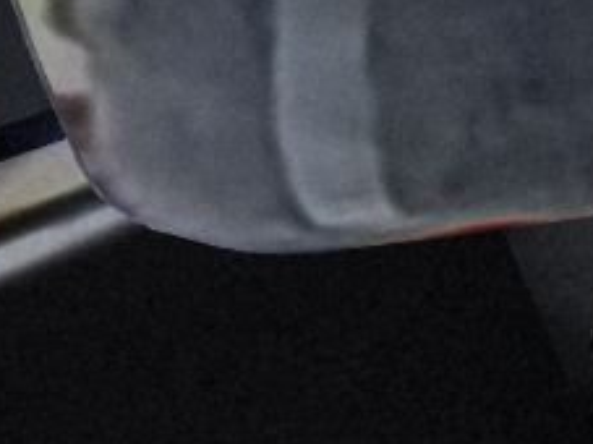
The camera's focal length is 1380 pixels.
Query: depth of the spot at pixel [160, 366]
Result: 942 mm
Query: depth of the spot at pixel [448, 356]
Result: 963 mm
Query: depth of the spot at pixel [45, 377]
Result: 936 mm
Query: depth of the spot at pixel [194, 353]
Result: 941 mm
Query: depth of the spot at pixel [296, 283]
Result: 929 mm
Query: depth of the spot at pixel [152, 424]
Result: 959 mm
